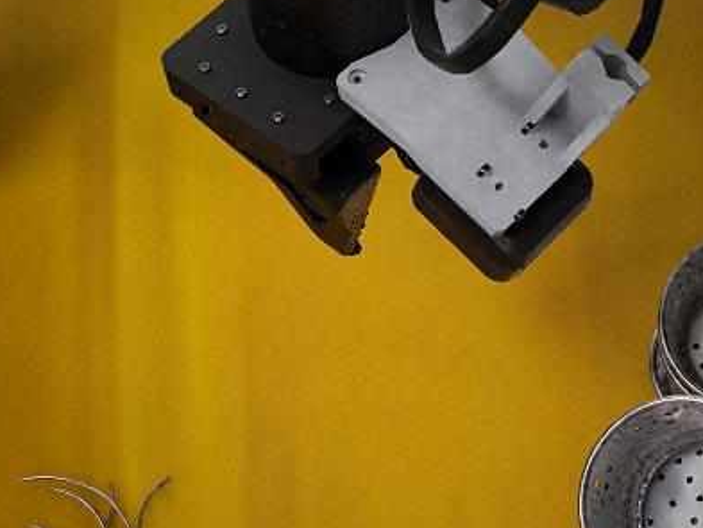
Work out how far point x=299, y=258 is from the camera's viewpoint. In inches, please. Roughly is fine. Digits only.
39

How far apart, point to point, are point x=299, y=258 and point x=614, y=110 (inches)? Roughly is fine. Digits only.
14

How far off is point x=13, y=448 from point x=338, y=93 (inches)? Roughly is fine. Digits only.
13

